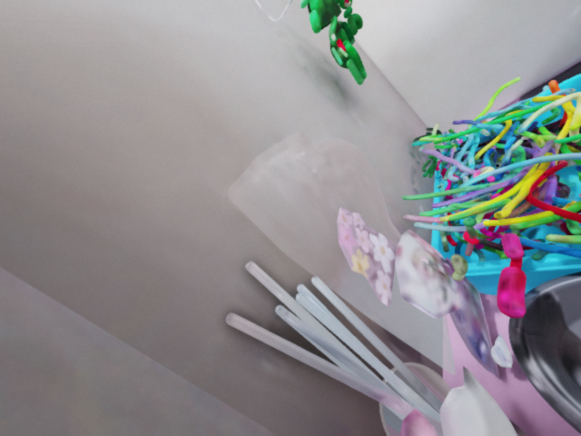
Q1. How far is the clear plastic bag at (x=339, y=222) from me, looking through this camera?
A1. 199 mm

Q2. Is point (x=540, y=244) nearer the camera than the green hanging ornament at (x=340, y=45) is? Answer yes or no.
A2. yes

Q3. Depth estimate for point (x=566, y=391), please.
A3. 138 mm

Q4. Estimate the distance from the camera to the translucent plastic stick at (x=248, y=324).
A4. 127 mm

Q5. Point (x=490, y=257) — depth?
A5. 264 mm

